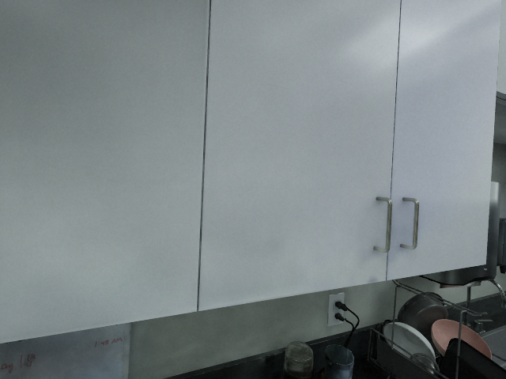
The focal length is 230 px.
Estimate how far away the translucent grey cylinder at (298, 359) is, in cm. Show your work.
Physical span ≈ 7.9 cm
Opposite edges: (284, 359), (312, 359)
Apparent span = 312 - 284 = 28 px
Distance = focal length * physical span / apparent span = 230 * 7.9 / 28 = 64.9 cm
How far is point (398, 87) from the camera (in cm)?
49.1
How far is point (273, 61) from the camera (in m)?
0.379
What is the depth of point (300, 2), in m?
0.394
